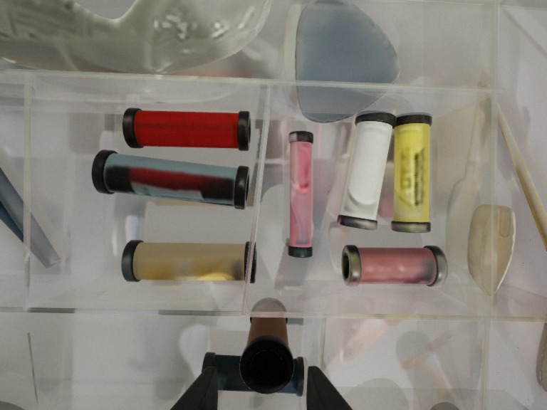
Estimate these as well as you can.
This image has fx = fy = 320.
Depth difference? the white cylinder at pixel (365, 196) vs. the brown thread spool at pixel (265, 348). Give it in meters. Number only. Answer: 0.037
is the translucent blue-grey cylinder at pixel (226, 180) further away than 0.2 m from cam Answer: No.
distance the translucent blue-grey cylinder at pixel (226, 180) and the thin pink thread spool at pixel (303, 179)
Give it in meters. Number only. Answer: 0.036
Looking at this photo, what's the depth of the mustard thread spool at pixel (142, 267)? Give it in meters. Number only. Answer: 0.142
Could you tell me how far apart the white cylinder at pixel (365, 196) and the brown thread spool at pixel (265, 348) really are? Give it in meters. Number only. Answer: 0.078
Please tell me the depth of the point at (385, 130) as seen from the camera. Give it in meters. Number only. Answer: 0.145
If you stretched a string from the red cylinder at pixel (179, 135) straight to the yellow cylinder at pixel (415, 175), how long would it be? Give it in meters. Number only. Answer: 0.108
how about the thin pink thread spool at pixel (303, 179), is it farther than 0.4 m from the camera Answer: No.
